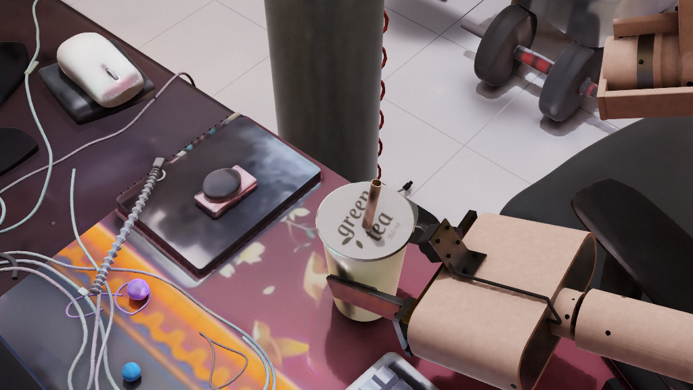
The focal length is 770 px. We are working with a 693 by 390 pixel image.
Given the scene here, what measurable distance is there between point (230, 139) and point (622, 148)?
26.79 inches

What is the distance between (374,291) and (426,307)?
0.059 meters

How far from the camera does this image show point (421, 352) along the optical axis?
0.598 meters

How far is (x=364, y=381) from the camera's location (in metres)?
0.664

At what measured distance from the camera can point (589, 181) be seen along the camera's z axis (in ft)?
3.909

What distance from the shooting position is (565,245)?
60.5 centimetres

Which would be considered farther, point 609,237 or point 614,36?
point 609,237

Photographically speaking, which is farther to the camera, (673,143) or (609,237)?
(673,143)

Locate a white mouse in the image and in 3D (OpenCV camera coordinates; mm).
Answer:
[105,60], at (-277, -154, 883)

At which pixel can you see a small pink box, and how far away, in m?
[216,206], 0.795 m

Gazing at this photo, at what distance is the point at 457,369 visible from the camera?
1.913ft

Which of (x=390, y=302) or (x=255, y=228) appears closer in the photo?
(x=390, y=302)

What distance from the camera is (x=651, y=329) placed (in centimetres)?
53.1

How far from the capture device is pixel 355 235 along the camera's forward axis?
64.5cm

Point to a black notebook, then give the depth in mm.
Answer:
[260,149], 858 mm

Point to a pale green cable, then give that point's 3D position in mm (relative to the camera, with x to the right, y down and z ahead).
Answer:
(32, 62), at (-379, -160, 931)

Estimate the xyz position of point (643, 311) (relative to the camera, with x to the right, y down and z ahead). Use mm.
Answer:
(210, 82, 542)

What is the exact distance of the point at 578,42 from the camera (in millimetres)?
1806

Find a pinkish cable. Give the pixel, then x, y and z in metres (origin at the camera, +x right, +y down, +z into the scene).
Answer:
(193, 84), at (-0.196, -0.142, 0.987)

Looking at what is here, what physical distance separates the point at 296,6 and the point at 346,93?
173 millimetres

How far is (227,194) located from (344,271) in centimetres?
19.3

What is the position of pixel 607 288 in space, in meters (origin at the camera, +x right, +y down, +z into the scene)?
(0.335, 0.120, 0.989)

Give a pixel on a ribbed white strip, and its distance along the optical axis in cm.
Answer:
(137,212), 79.0 cm
